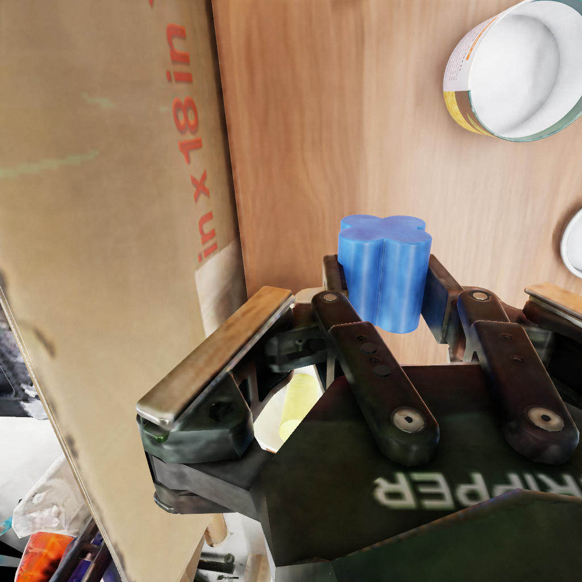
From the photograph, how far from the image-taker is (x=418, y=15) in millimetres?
230

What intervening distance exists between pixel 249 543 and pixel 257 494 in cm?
203.7

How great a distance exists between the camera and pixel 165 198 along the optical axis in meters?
0.25

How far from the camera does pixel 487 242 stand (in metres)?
0.28

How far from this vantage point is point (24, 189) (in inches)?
6.32

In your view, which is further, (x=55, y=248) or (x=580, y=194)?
(x=580, y=194)

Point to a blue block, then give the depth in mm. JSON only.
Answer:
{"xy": [381, 275], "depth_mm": 154}

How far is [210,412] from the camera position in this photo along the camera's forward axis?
8.2 centimetres

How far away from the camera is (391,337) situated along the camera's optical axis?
33.0 centimetres

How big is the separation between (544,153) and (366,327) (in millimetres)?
236

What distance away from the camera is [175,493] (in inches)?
3.35

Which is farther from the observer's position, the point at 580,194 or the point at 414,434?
the point at 580,194

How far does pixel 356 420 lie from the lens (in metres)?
0.08

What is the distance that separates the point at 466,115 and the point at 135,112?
18.7 cm

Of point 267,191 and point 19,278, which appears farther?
point 267,191

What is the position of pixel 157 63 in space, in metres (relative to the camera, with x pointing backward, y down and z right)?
(-0.234, -0.138, -0.081)

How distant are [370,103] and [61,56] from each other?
176 millimetres

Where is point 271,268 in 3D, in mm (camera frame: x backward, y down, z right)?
(-315, -18, -16)
